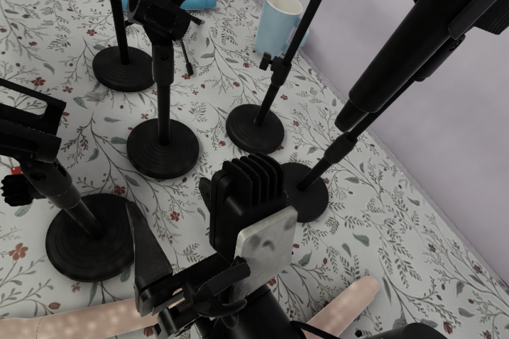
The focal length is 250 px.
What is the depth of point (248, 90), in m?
0.533
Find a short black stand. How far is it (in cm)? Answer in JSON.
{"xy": [112, 70], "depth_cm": 44.3}
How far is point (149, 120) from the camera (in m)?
0.412
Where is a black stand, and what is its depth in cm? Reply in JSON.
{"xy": [156, 154], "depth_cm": 38.3}
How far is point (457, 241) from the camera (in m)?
0.473
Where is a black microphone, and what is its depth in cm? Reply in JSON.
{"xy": [370, 98], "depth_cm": 21.8}
